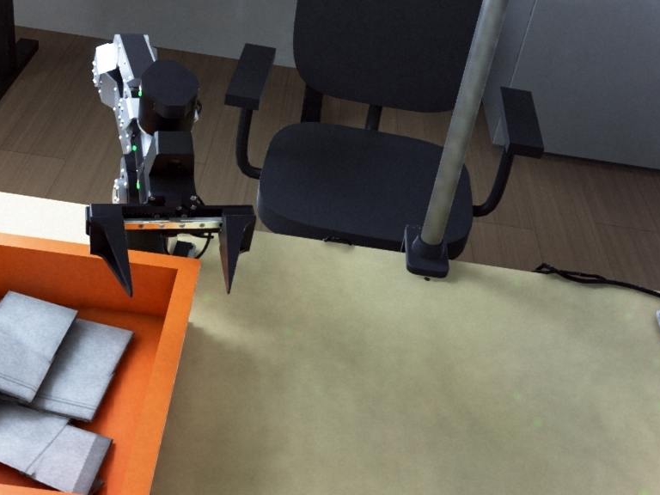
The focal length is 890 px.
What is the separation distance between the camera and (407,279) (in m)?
1.120

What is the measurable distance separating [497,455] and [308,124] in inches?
54.73

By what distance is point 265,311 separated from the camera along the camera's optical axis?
102.8cm

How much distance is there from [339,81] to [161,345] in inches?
53.74

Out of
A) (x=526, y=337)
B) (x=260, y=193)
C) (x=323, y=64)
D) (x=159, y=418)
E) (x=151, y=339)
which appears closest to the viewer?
(x=159, y=418)

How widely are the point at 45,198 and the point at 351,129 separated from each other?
0.981 m

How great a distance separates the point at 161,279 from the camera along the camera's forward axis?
953 millimetres

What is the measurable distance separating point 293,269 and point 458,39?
112.7cm

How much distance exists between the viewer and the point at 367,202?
1937 millimetres

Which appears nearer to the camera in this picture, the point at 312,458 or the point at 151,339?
the point at 312,458

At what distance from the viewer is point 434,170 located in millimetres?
2091

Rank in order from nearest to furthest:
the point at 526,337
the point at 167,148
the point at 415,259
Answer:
the point at 167,148 → the point at 526,337 → the point at 415,259

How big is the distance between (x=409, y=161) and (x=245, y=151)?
391mm

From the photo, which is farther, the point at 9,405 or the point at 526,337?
the point at 526,337

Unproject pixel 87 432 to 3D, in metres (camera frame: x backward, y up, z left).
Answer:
(-0.831, -0.176, 0.230)

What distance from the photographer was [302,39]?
2067mm

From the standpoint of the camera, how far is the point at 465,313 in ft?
3.557

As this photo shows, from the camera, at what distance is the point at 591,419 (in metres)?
0.971

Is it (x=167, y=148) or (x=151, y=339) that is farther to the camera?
(x=151, y=339)

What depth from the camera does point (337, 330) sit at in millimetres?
1022

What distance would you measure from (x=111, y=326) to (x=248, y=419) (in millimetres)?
194

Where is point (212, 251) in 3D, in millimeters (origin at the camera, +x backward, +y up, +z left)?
(-1104, -5, 147)

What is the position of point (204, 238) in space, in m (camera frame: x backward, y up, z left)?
(-1.123, 0.012, 0.160)
